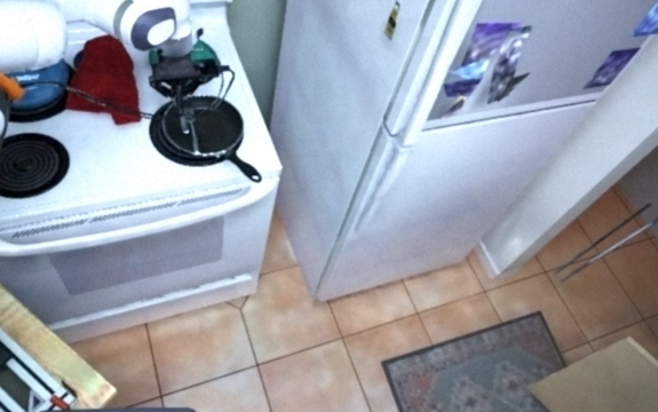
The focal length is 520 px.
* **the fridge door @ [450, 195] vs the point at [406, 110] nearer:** the point at [406, 110]
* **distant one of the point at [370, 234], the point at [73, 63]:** the point at [370, 234]
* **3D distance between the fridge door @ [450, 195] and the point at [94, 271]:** 1.09 m
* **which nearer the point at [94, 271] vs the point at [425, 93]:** the point at [425, 93]
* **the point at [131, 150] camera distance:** 1.33 m
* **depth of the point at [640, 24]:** 1.22 m
